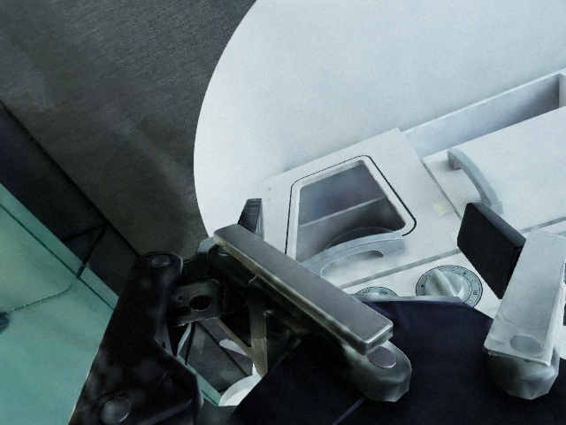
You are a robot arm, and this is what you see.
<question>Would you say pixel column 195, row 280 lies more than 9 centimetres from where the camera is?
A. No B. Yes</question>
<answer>B</answer>
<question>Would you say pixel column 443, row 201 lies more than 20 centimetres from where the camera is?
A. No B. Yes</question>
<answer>B</answer>
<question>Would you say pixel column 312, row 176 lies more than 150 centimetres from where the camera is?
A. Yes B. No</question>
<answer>B</answer>
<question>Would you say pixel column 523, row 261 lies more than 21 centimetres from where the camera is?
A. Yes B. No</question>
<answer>B</answer>
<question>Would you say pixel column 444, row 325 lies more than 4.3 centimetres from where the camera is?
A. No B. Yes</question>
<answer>B</answer>
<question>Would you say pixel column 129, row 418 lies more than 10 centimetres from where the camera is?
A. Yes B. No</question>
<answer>B</answer>
